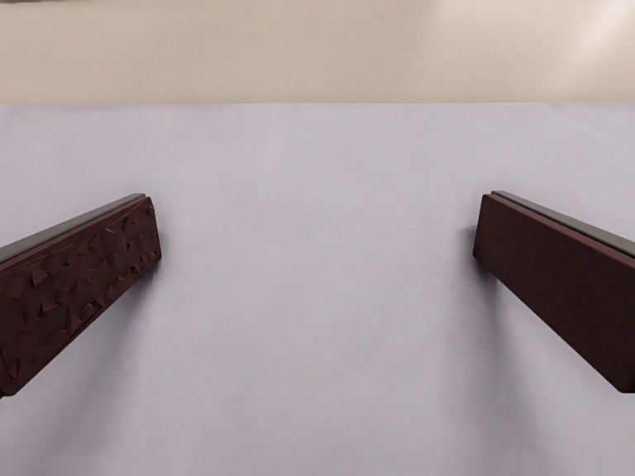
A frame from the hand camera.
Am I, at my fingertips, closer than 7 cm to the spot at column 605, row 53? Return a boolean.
false
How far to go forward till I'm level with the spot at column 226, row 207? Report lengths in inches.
approx. 0.5 in
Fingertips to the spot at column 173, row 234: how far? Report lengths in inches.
approx. 1.8 in
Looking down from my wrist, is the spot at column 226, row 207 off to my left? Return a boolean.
true
